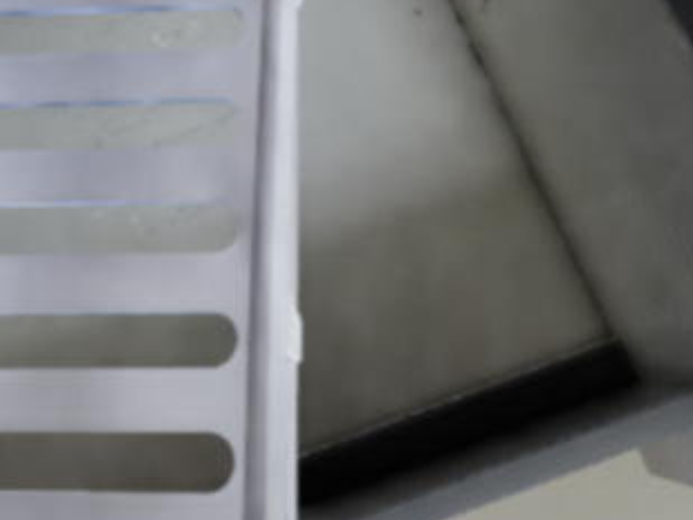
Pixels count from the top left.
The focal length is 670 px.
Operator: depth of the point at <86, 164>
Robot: Around 11.6 cm.
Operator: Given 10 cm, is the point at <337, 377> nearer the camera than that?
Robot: No
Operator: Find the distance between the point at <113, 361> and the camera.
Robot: Close to 32.5 cm.
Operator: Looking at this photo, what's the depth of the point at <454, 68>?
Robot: It's roughly 35.6 cm from the lens.
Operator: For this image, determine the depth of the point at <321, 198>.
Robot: 34.2 cm from the camera.
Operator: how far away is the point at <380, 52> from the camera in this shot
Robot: Estimated at 35.7 cm.
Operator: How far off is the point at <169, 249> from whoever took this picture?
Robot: 33.6 cm from the camera.
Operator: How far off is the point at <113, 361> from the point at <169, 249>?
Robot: Approximately 6.1 cm.
